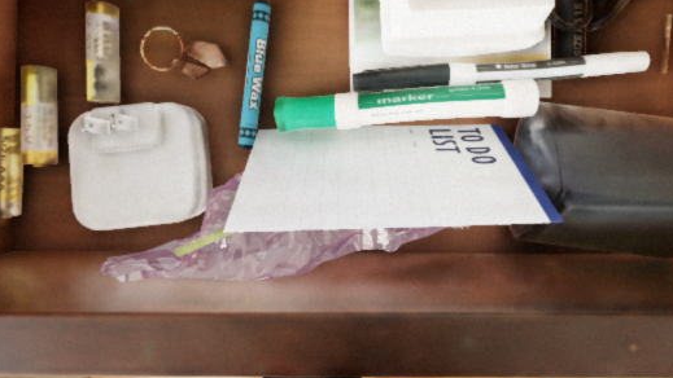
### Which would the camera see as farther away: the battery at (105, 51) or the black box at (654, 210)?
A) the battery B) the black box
A

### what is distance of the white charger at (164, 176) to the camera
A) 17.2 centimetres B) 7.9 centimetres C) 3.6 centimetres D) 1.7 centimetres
A

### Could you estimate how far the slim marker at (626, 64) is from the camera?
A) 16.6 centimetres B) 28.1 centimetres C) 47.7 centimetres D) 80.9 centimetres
A

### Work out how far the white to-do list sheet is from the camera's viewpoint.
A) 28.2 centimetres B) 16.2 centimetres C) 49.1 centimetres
B

